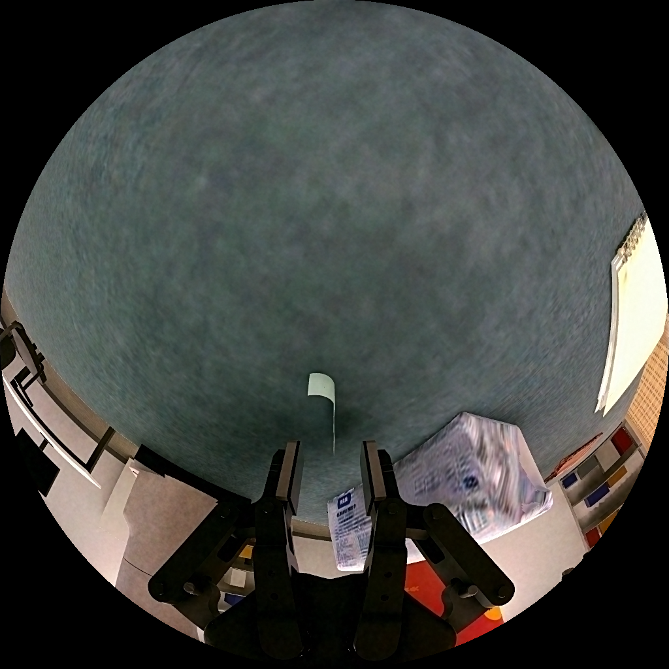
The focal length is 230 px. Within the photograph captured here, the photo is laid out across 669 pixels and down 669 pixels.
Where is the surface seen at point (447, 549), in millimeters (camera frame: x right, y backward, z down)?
(42, -51, 80)

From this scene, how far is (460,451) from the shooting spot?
13.2 cm

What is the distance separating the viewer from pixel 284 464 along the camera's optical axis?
9.7 centimetres

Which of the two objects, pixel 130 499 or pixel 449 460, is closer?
pixel 449 460

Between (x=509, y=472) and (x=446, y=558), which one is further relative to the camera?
(x=509, y=472)

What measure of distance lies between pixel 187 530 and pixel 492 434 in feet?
1.11

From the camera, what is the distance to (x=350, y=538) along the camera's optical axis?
16.8 centimetres

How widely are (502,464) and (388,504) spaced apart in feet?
0.34

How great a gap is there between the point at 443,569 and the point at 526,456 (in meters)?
0.14

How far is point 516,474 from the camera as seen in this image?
4.11 inches

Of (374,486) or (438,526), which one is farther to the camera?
(374,486)

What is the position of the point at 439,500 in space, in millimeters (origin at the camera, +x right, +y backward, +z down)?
(71, -117, 113)

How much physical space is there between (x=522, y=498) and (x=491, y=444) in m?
0.05

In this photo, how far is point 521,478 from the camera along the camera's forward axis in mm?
101

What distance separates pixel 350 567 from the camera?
146mm

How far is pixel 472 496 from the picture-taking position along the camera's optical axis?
10.3cm

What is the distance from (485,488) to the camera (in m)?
0.10

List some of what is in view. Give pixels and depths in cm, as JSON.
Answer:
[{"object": "curled strip", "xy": [317, 385], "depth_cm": 12.0}]
